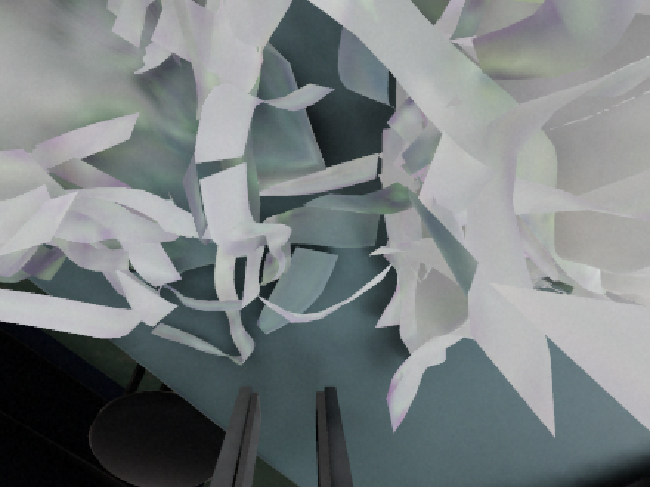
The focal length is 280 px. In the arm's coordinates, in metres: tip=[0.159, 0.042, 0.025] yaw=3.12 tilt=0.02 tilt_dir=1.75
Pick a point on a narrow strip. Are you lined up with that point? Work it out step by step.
Narrow strip: at (164, 332)
Spot straight below the gripper: (292, 319)
Offset right in the picture ≈ -0.066 m
Offset up in the picture ≈ -0.006 m
Picture right, in the arm's axes = (cos(yaw), sin(yaw)) = (cos(3.12), sin(3.12)) = (-1.000, 0.022)
Picture up, in the arm's axes = (-sin(yaw), cos(yaw)) = (-0.022, -1.000)
Move = offset right × picture right + offset up × picture up = -0.066 × (-1.000, 0.022) + (-0.006) × (-0.022, -1.000) = (0.066, 0.005) m
Target = tip + move = (0.159, 0.042) + (0.066, 0.005) = (0.225, 0.047) m
Distance to move = √(0.066² + 0.005²) = 0.066 m
Lined up (within 0.02 m)? 0.066 ≥ 0.02, so no
